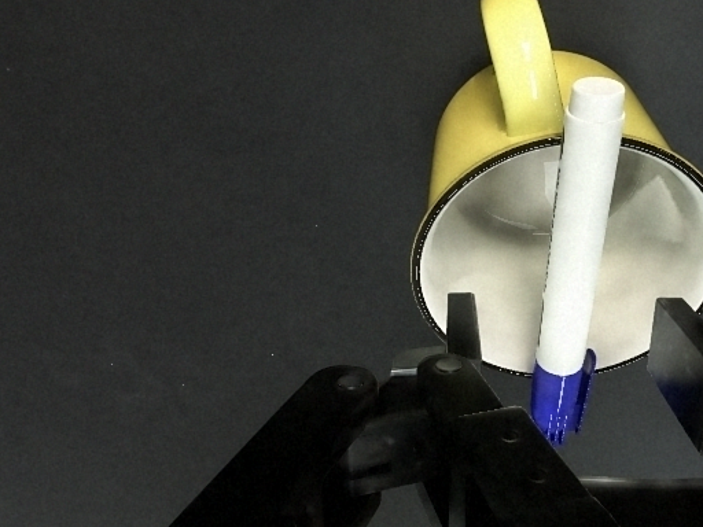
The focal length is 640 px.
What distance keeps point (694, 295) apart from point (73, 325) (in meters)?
0.306

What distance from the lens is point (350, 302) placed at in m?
0.328

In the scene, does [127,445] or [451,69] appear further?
[127,445]

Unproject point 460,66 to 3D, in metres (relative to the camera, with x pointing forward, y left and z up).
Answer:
(0.243, -0.043, 0.077)

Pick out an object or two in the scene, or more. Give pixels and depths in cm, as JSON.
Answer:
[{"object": "white marker", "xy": [573, 284], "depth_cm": 17.6}]

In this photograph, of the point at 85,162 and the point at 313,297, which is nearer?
the point at 85,162

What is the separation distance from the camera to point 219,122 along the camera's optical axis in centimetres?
27.3

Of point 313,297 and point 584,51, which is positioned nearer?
point 584,51

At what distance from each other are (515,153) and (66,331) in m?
0.285

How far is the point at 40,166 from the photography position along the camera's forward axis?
0.299m

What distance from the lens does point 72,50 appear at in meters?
0.261

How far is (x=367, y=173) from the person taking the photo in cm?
27.9

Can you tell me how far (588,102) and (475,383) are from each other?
0.074 m

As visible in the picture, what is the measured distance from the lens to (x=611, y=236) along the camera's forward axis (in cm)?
25.0

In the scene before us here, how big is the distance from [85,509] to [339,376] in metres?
0.426

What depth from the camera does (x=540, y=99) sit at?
170 millimetres

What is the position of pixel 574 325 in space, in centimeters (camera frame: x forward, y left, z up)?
(18.5, -6.6, -1.9)

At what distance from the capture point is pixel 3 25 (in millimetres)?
259
